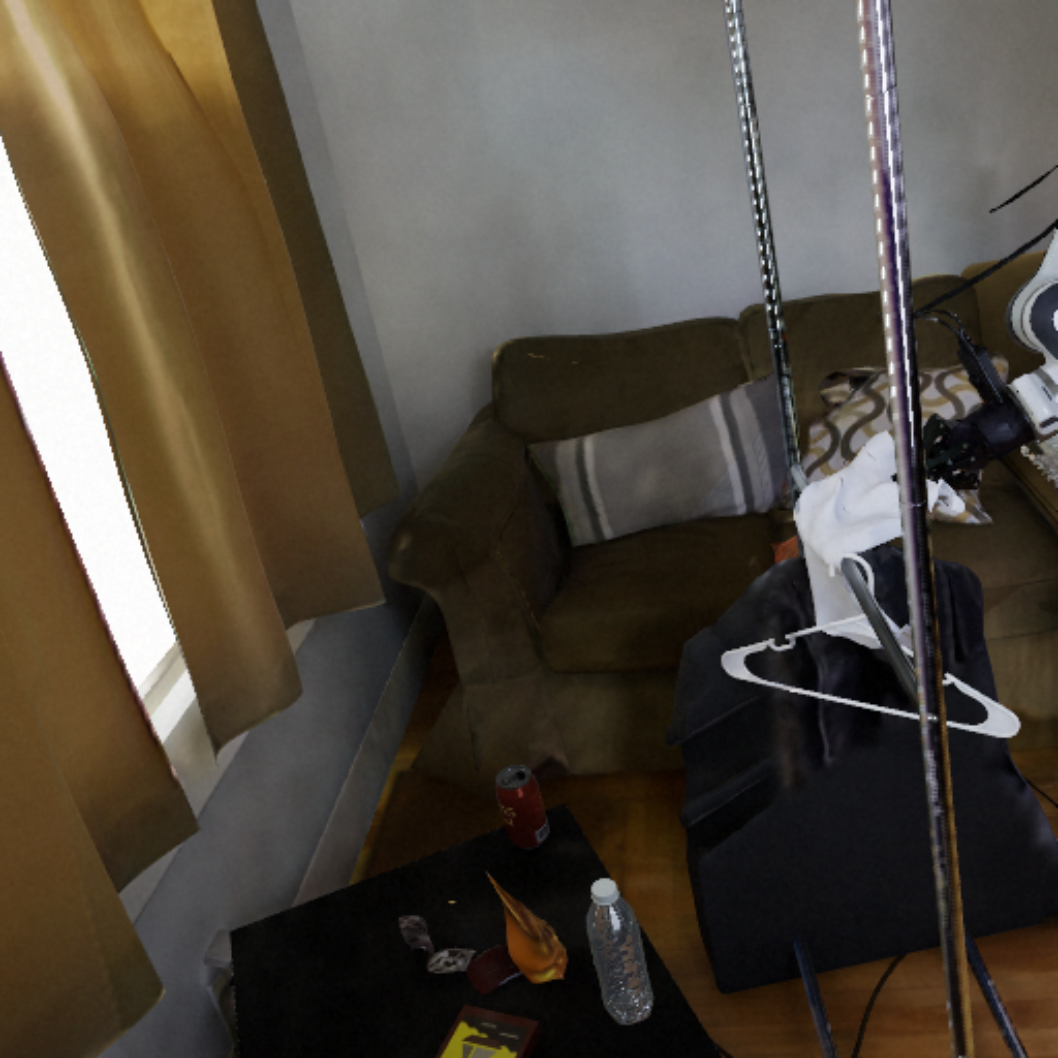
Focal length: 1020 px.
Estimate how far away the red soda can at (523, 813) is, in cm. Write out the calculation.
Physical span ≈ 12.6 cm
Endpoints: (510, 766), (533, 846)
Apparent span = √((533 - 510)² + (846 - 766)²) = 83 px
Distance = focal length · physical span / apparent span = 1020 · 12.6 / 83 = 154.8 cm
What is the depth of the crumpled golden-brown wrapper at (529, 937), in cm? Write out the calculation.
Physical span ≈ 12.6 cm
Endpoints: (503, 890), (552, 979)
Apparent span = √((552 - 503)² + (979 - 890)²) = 102 px
Distance = focal length · physical span / apparent span = 1020 · 12.6 / 102 = 126.0 cm
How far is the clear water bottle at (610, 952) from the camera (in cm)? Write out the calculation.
Physical span ≈ 5.9 cm
Endpoints: (593, 956), (642, 946)
Apparent span = √((642 - 593)² + (956 - 946)²) = 50 px
Distance = focal length · physical span / apparent span = 1020 · 5.9 / 50 = 120.4 cm
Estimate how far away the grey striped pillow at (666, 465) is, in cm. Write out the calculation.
Physical span ≈ 27.0 cm
Endpoints: (653, 419), (683, 520)
Apparent span = √((683 - 653)² + (520 - 419)²) = 105 px
Distance = focal length · physical span / apparent span = 1020 · 27.0 / 105 = 262.3 cm
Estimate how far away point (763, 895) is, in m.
1.682
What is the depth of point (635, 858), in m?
2.117
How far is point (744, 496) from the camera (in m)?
2.475
